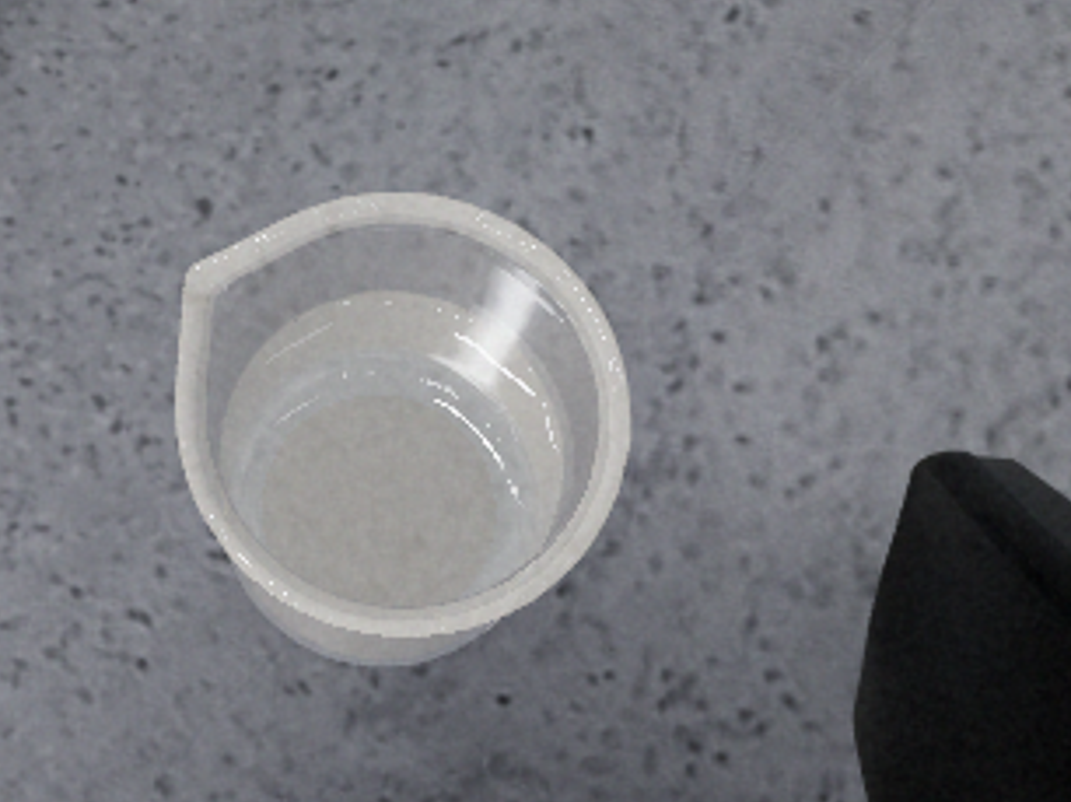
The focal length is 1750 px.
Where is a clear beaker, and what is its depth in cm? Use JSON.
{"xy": [428, 436], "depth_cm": 21.5}
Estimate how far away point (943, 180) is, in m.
0.260
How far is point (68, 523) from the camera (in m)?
0.243
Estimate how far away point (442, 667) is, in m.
0.236
